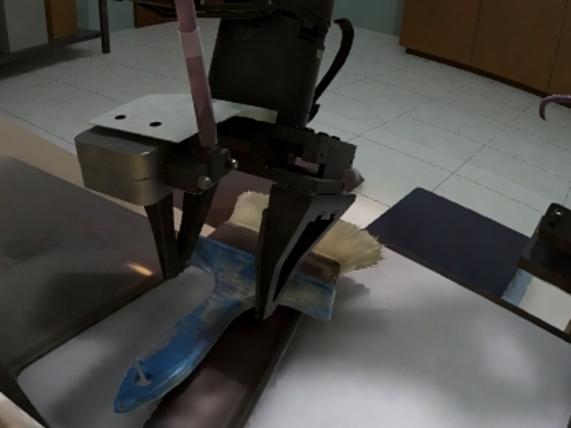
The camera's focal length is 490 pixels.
<question>How far is the blue handled brush at (214, 314) from where the picture was taken? Roughly is fine. Write numbers in words.</question>
<answer>Eleven inches</answer>
<question>Is the point at (535, 195) farther from the camera than the point at (271, 202)? (yes/no)</question>
<answer>Yes</answer>
<question>What's the range from the camera to the point at (564, 170)? Roughly is fine. Write numbers in words.</question>
<answer>Fifty-five inches</answer>
<question>Which one is closer up, the point at (364, 187) or the point at (87, 139)?</question>
<answer>The point at (87, 139)</answer>
<question>Distance of the point at (331, 261) from the lens? Roughly is fine. Write numbers in words.</question>
<answer>Thirteen inches</answer>
